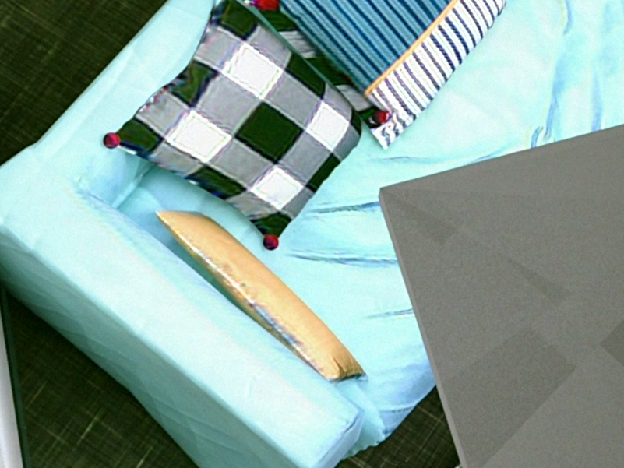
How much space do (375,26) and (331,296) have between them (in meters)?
0.571

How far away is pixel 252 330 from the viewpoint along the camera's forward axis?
11.371 feet

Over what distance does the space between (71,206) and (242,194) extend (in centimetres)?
37.1

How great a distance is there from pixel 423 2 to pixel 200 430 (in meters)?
1.020

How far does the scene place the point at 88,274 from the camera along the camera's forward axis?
3.492 metres

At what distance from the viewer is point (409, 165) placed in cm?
382.6

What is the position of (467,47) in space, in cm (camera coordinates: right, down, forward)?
(33.5, -40.4, 384.3)

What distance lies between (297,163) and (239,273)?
0.304m

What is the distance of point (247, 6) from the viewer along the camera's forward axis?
12.169 feet

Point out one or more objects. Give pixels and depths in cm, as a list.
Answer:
- blue striped pillow [397, 40]: 373.2 cm
- plain tan pillow [253, 275]: 355.9 cm

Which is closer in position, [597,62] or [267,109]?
[267,109]

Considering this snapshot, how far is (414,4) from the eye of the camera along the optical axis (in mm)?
3736

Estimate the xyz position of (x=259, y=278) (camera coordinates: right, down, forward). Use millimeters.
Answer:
(-105, 89, 3563)

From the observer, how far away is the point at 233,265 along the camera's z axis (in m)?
3.550

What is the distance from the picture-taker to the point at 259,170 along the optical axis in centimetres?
368.0

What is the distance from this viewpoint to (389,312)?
372.2 cm

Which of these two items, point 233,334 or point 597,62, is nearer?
point 233,334
